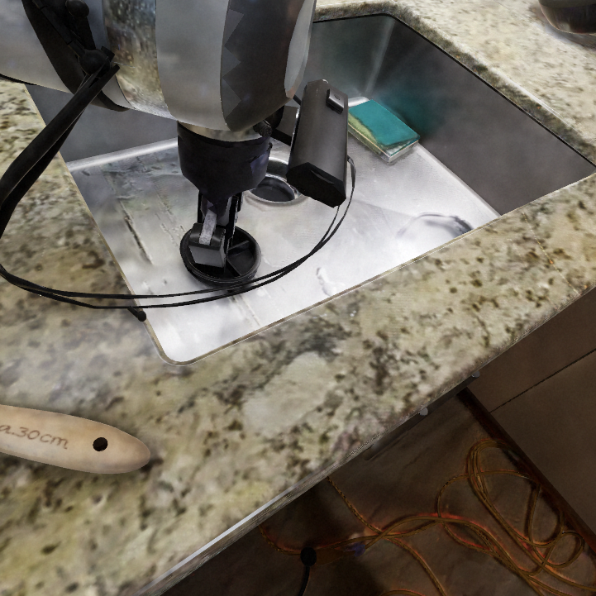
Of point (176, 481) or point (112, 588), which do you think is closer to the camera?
point (112, 588)

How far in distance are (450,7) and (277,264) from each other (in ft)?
1.61

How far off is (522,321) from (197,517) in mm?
252

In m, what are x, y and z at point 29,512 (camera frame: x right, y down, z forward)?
(-0.123, 0.099, 0.186)

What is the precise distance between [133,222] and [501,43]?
22.01 inches

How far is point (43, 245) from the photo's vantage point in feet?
0.88

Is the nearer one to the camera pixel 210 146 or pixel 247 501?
pixel 247 501

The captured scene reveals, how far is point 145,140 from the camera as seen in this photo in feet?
1.82

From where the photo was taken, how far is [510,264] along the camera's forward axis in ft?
1.09

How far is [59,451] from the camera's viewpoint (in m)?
0.18

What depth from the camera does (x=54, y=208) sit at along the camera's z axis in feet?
0.94

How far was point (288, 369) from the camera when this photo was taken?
0.814 ft

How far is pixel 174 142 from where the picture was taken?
1.907ft

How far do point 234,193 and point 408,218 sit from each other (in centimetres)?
31.6

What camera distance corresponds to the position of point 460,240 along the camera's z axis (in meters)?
0.34

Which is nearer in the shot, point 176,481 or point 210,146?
point 176,481

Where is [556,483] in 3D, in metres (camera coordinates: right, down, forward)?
(0.621, 0.445, 0.986)
